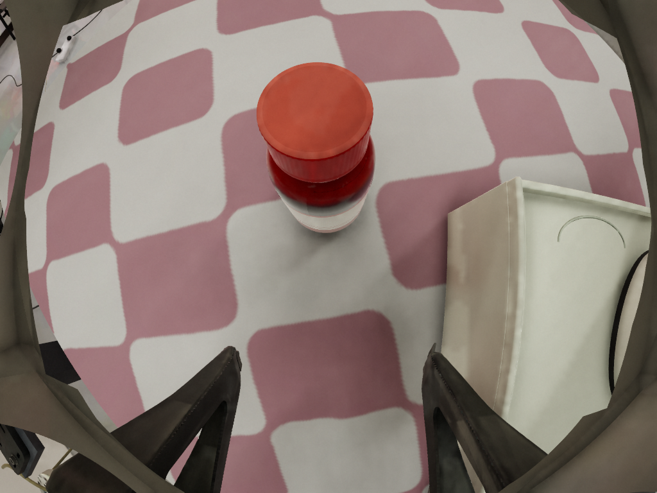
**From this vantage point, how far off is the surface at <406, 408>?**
Approx. 16.2 centimeters.

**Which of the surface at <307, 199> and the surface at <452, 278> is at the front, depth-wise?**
The surface at <307, 199>.

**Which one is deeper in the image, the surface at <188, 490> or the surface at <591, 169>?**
The surface at <591, 169>.

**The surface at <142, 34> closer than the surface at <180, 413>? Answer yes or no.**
No.

